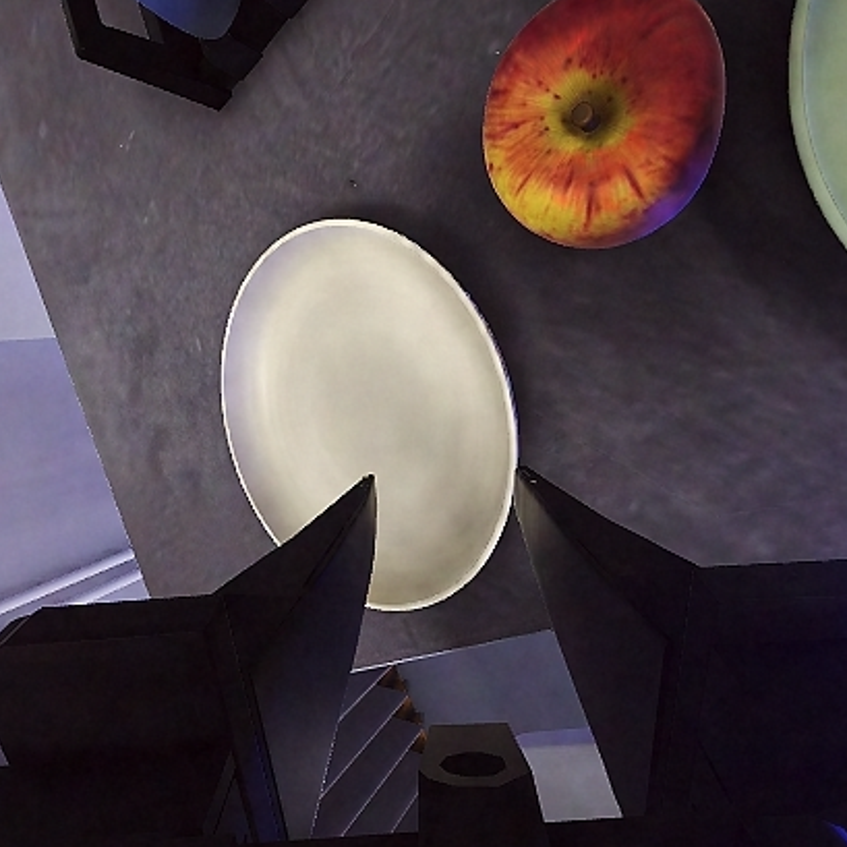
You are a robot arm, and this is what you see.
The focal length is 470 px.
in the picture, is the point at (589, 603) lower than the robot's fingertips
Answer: yes
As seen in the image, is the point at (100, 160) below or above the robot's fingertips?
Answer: above
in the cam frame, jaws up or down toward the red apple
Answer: up
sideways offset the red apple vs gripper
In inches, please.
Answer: right 1.5 inches
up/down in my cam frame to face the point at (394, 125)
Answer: up
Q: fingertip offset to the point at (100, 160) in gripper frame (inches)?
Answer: left 11.0 inches, up 4.7 inches, forward 12.9 inches
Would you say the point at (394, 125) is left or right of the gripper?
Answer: left
